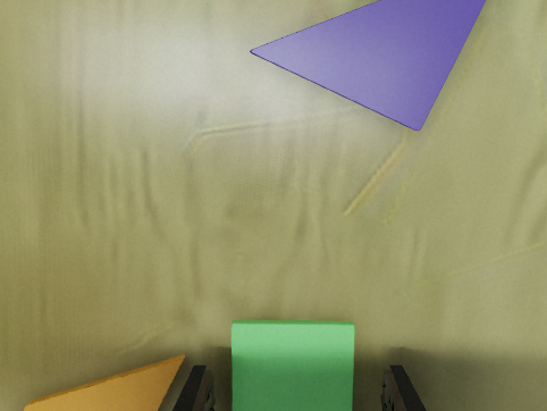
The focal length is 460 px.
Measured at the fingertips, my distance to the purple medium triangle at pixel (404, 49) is 11.6 cm.
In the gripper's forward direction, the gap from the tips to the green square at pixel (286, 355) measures 1.2 cm.
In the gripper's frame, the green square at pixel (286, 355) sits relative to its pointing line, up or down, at 0.9 cm up.
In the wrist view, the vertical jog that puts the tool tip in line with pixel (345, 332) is 1.8 cm up.
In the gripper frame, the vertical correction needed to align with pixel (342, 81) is 10.1 cm up.
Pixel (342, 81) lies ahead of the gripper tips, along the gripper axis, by 1.3 cm.
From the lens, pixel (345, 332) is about 15.7 cm away.
